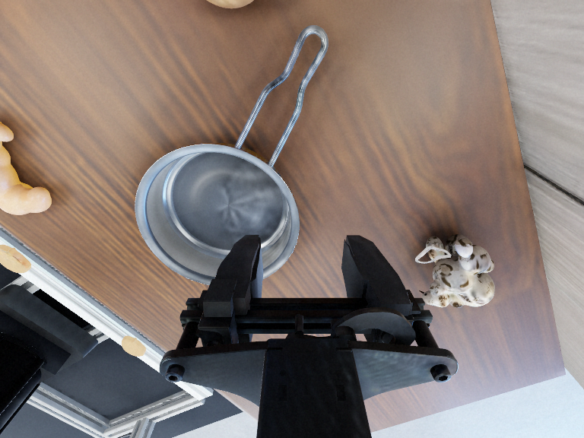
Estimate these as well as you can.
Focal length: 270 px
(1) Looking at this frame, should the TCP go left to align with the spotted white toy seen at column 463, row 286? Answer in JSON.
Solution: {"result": false}
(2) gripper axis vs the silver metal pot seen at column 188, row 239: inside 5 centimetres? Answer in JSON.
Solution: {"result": false}
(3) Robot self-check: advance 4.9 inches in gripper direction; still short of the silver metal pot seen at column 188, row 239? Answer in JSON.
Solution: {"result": false}
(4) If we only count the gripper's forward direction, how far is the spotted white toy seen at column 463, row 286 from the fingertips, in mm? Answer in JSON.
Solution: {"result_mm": 18}
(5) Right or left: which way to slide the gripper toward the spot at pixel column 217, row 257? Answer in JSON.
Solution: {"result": "left"}
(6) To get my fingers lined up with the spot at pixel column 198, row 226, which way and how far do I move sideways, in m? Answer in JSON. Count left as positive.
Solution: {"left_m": 0.08}
